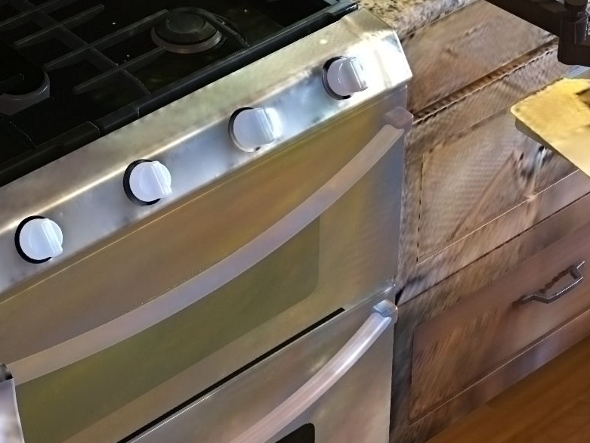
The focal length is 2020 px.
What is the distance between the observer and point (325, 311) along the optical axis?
247.1 centimetres

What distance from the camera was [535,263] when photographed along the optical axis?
290.9 cm

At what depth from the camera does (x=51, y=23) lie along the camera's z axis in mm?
2310

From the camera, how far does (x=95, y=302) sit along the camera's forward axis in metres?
2.162

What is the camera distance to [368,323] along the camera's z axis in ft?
8.243

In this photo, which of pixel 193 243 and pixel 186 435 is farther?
pixel 186 435

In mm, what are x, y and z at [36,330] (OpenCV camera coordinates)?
(-272, 115, 2119)

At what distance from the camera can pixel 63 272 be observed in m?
2.103

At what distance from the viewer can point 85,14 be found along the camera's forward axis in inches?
91.48

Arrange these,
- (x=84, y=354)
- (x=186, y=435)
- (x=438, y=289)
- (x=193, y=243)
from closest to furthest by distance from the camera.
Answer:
1. (x=84, y=354)
2. (x=193, y=243)
3. (x=186, y=435)
4. (x=438, y=289)

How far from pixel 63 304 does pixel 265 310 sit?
0.330 meters

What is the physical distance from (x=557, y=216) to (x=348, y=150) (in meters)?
0.621

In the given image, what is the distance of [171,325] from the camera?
7.456 ft

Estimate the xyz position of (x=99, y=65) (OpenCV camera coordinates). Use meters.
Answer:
(-0.220, -0.176, 2.264)

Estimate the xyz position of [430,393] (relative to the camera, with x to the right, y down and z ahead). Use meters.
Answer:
(0.194, 0.245, 2.890)

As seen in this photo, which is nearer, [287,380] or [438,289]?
[287,380]

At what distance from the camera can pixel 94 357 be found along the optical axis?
7.234ft

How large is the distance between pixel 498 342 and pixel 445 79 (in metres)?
0.566

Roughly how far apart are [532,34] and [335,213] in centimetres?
41.1

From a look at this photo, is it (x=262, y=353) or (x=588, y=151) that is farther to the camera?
(x=262, y=353)

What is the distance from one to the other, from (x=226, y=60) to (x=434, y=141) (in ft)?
1.347

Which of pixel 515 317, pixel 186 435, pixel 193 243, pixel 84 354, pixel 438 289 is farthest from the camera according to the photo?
pixel 515 317

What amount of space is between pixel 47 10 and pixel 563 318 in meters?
1.064
